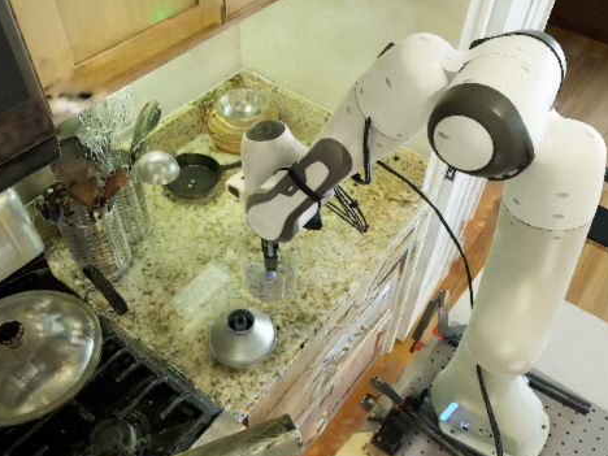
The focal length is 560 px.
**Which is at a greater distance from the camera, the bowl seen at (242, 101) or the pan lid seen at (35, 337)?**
bowl

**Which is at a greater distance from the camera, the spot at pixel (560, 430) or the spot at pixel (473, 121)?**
spot at pixel (560, 430)

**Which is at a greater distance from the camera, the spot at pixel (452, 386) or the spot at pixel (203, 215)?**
spot at pixel (203, 215)

